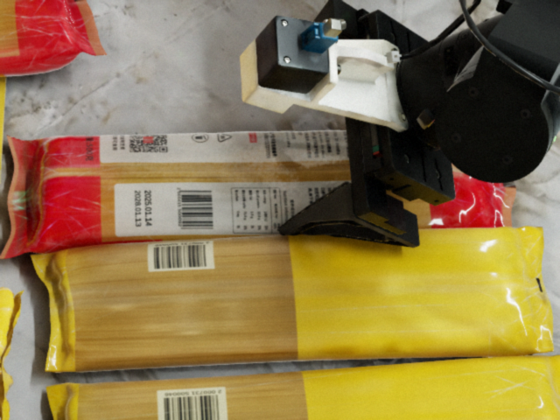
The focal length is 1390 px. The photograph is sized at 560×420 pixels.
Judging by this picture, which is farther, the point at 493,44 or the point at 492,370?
the point at 492,370

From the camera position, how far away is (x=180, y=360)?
0.786 meters

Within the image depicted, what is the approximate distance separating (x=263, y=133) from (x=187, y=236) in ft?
0.292

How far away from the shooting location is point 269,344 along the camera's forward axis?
0.789m

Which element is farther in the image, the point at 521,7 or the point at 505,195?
the point at 505,195

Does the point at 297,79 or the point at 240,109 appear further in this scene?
the point at 240,109

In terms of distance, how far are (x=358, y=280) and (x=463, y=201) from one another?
0.091m

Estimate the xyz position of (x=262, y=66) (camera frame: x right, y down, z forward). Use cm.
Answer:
(-0.9, -7.4, 72.0)

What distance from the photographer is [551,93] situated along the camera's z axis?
2.183 feet

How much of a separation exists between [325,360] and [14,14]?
0.299 meters

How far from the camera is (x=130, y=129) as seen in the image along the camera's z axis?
2.930ft

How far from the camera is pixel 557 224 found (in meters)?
0.872

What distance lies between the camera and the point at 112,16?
946mm

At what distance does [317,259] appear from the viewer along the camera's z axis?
0.810m

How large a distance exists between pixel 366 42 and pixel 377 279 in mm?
139

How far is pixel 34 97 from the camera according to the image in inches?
35.53

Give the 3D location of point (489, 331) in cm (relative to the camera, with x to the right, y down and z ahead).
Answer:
(12.0, 7.0, 79.9)
